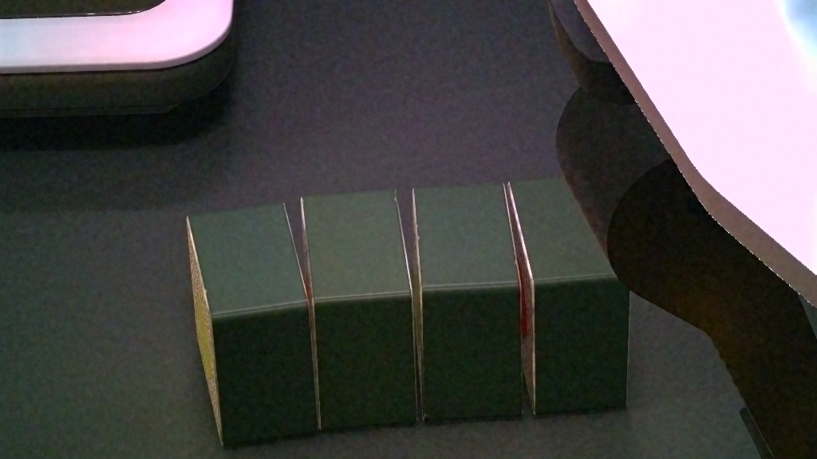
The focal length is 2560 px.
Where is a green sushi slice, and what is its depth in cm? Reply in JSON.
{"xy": [464, 298], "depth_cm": 54.0}
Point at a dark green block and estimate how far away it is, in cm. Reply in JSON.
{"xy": [276, 344], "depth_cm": 54.1}
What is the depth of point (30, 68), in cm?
61.5
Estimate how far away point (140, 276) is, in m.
0.604
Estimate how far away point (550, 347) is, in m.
0.550
